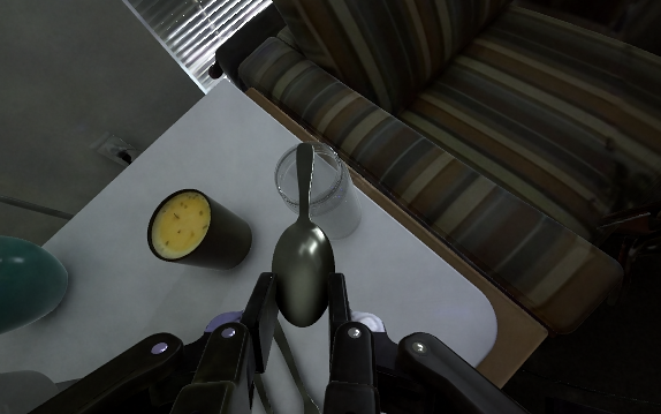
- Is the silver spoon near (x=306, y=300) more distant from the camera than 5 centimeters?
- Yes.
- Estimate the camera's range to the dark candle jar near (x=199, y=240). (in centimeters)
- Approximately 31.7 centimeters.
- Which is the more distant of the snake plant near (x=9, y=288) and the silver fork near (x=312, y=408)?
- It would be the snake plant.
